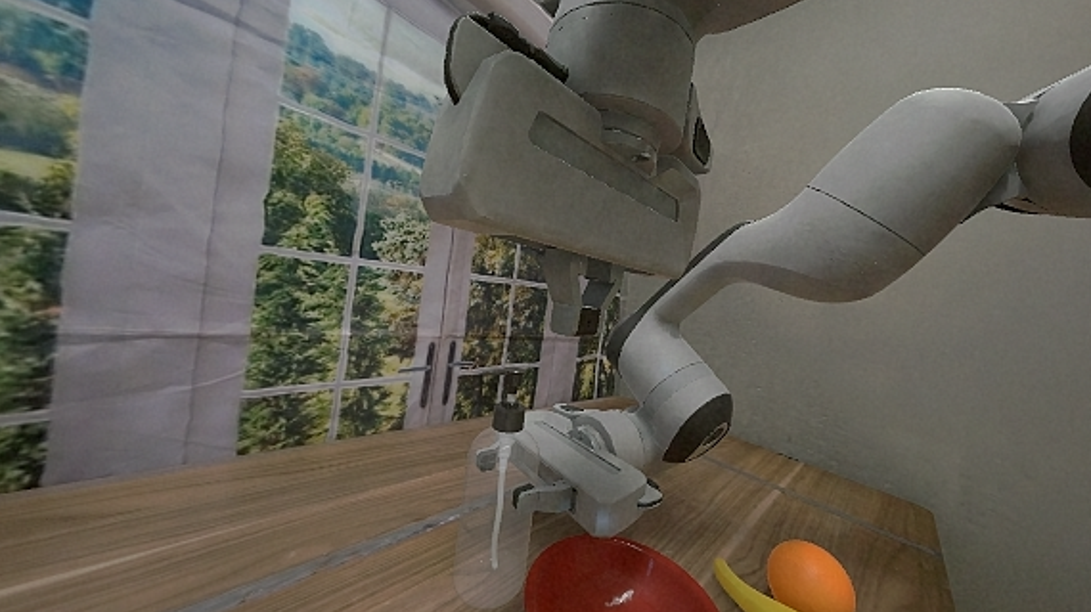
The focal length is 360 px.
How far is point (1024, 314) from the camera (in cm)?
67.0
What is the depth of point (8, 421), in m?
0.367
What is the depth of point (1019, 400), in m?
0.660
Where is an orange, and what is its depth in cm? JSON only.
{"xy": [802, 590], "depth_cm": 35.8}
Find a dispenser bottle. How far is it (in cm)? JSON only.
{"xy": [504, 461], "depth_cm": 32.2}
